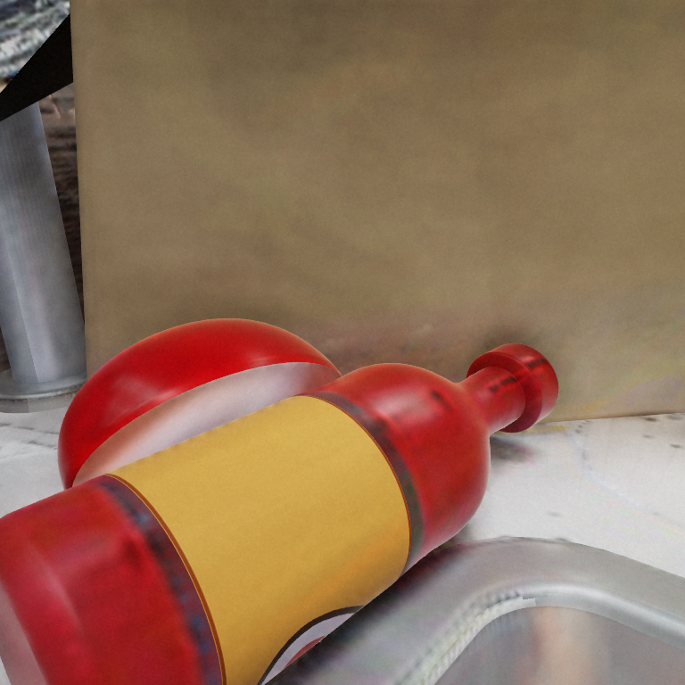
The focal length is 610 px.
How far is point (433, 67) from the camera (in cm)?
12.5
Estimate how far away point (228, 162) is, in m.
0.13
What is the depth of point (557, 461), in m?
0.14
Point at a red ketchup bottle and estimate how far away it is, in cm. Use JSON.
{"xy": [119, 574], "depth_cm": 6.2}
